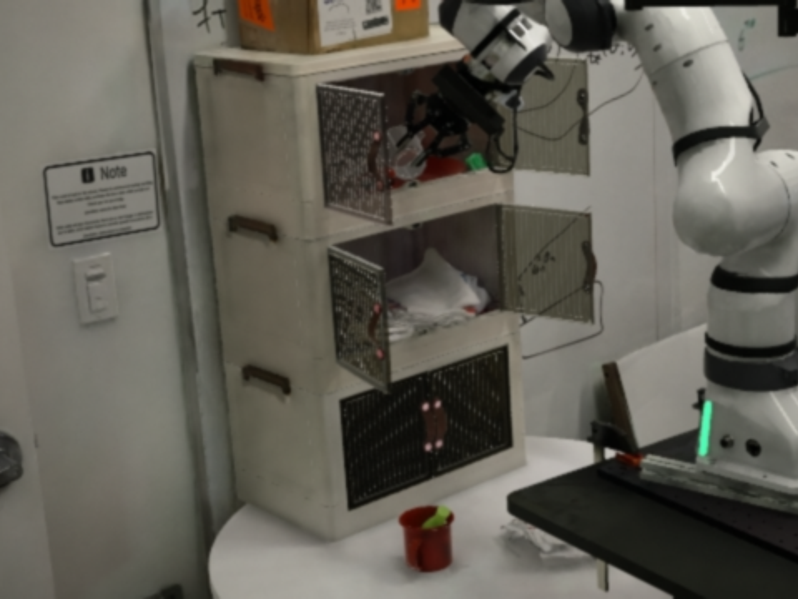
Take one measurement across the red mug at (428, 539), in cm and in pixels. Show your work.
Physical size ≈ 7.9 cm
Endpoints: (403, 539), (452, 539)
Size in pixels = 452 - 403 = 49 px
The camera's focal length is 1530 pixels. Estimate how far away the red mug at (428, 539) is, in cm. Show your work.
Distance from the camera = focal length * physical size / size in pixels = 1530 * 7.9 / 49 = 246.7 cm
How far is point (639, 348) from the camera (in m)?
3.531
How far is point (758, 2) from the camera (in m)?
1.405
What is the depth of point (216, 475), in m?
2.826
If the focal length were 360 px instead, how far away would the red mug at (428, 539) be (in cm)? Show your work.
Distance from the camera = focal length * physical size / size in pixels = 360 * 7.9 / 49 = 58.0 cm
